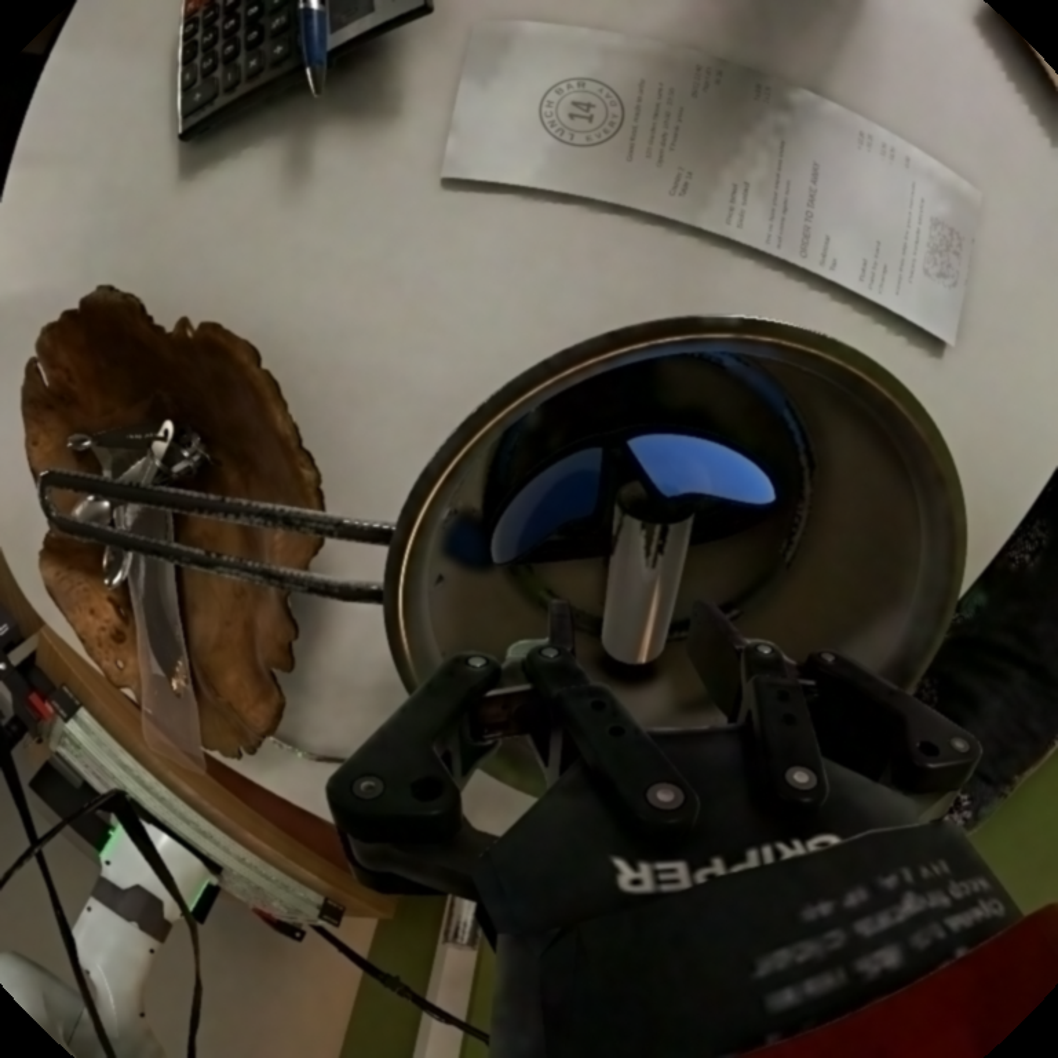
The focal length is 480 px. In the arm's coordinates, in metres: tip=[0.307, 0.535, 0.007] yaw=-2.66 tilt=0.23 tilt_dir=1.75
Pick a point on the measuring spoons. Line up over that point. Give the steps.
Measuring spoons: pixel (181, 460)
Going straight down, the gripper lands at: (624, 582)
Gap right in the image ~ -0.221 m
Gap up in the image ~ 0.040 m
Image right, in the arm's axes = (cos(yaw), sin(yaw)) = (cos(-2.66), sin(-2.66)) = (-0.886, -0.463)
Image up, in the arm's axes = (-sin(yaw), cos(yaw)) = (0.463, -0.886)
Move = gap right * image right + gap up * image up = -0.221 * (-0.886, -0.463) + 0.040 * (0.463, -0.886) = (0.214, 0.067) m
Target = tip + move = (0.307, 0.535) + (0.214, 0.067) = (0.521, 0.602) m
Length of the move = sqrt(0.214**2 + 0.067**2) = 0.224 m
Lined up before moving (within 0.02 m)? 0.224 >= 0.02, so no
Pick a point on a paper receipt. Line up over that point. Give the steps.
Paper receipt: pixel (867, 237)
Going straight down, the gripper lands at: (624, 582)
Gap right in the image ~ 0.099 m
Gap up in the image ~ 0.153 m
Image right, in the arm's axes = (cos(yaw), sin(yaw)) = (cos(-2.66), sin(-2.66)) = (-0.886, -0.463)
Image up, in the arm's axes = (-sin(yaw), cos(yaw)) = (0.463, -0.886)
Move = gap right * image right + gap up * image up = 0.099 * (-0.886, -0.463) + 0.153 * (0.463, -0.886) = (-0.017, -0.181) m
Target = tip + move = (0.307, 0.535) + (-0.017, -0.181) = (0.290, 0.354) m
Length of the move = sqrt((-0.017)**2 + (-0.181)**2) = 0.182 m
Lined up before moving (within 0.02 m)? 0.182 >= 0.02, so no
